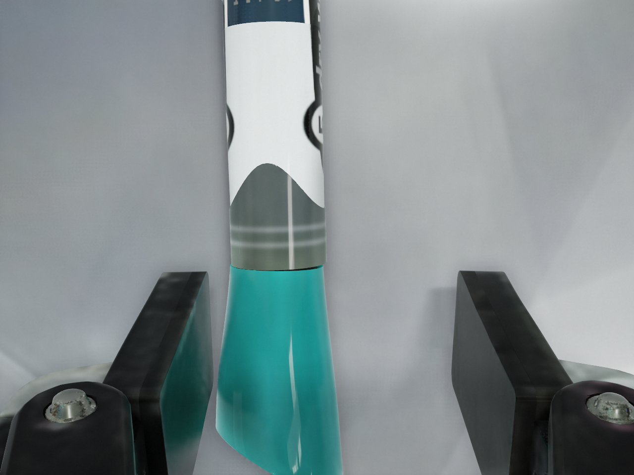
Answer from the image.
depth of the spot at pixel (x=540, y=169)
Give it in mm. roughly 129 mm
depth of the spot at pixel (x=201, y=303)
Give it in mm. roughly 110 mm
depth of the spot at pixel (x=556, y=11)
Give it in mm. roughly 126 mm
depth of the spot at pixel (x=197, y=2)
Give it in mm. roughly 126 mm
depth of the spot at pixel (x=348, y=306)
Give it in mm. roughly 133 mm
